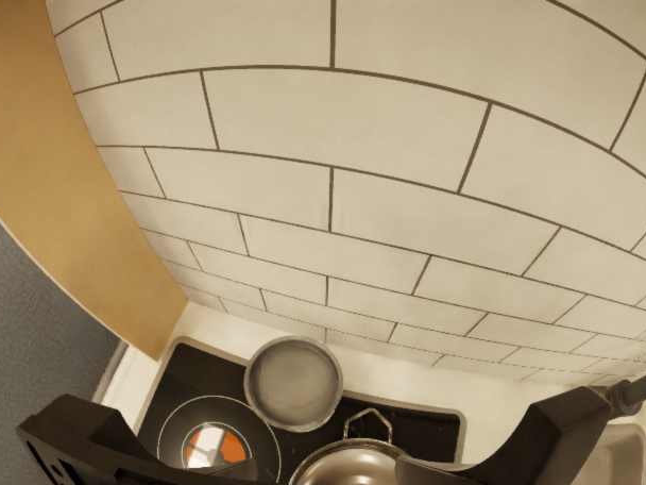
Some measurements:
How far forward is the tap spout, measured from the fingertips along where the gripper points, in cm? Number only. 1.6
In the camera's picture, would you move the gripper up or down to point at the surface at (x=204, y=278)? up
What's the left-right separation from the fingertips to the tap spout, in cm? 28.4 to the right
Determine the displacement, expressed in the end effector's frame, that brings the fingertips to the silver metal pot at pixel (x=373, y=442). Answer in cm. 3.3 to the right, then 2.6 down, then 4.2 forward
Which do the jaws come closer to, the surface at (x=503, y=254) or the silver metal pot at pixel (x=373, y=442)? silver metal pot at pixel (x=373, y=442)
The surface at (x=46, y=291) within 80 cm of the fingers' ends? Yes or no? Yes.
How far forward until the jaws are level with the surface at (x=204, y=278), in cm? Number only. 11.0
